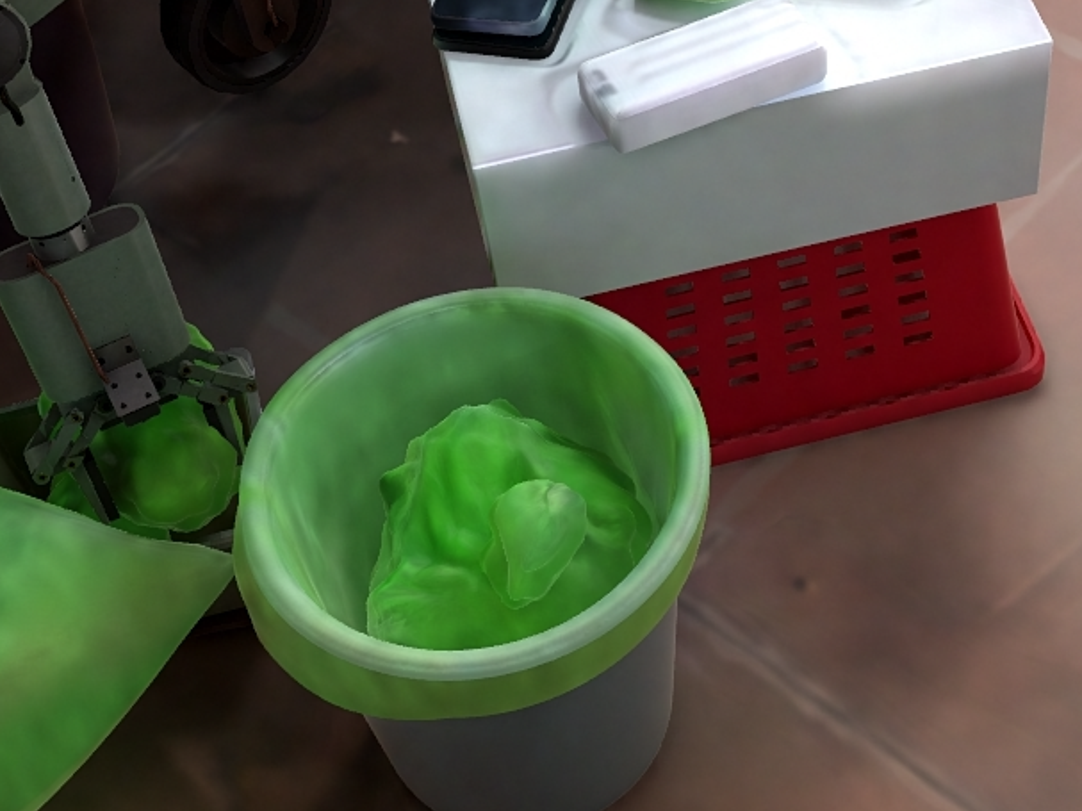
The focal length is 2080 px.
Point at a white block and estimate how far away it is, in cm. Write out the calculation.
Position in the image: (687, 73)
Opposite edges: (590, 113), (814, 31)
Size in the image = √((814 - 590)² + (113 - 31)²) = 239 px
True size ≈ 14.0 cm
Depth = focal length × true size / size in the image = 2080 × 14.0 / 239 = 121.8 cm
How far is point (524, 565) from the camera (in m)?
1.14
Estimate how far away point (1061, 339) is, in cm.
152.3
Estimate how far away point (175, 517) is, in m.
1.33
